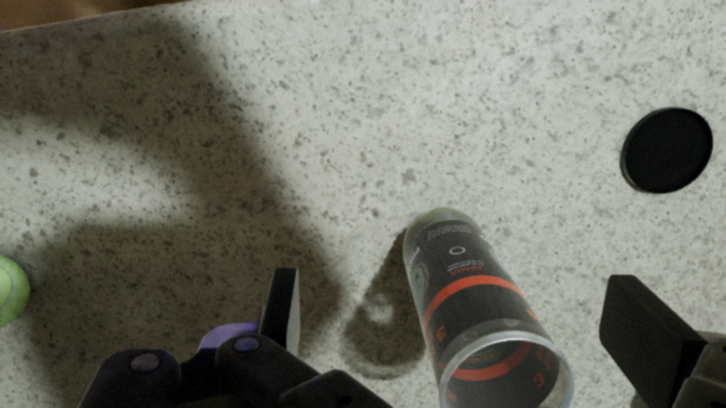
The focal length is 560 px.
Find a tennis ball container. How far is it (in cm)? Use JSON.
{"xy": [476, 312], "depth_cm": 33.0}
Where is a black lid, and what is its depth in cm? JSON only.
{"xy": [665, 143], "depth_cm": 49.0}
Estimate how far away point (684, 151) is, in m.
0.49
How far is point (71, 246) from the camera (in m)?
0.50
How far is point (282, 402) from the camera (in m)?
0.09
